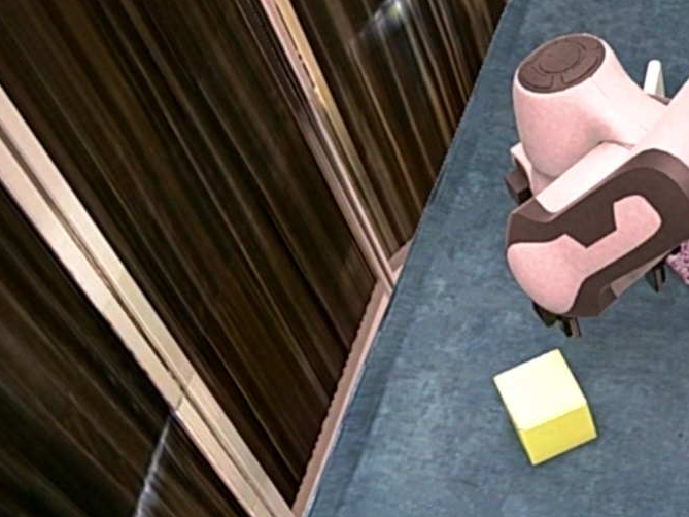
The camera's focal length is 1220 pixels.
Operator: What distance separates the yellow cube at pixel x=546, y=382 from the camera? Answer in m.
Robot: 1.18
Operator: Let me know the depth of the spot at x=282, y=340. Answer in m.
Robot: 1.90
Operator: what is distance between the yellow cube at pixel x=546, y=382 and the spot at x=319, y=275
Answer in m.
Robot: 0.88
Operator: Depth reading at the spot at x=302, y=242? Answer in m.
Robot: 1.95
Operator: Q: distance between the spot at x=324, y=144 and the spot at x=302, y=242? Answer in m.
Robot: 0.17
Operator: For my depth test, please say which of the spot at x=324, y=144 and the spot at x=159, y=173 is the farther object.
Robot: spot at x=324, y=144
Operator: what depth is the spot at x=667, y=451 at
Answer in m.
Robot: 1.17
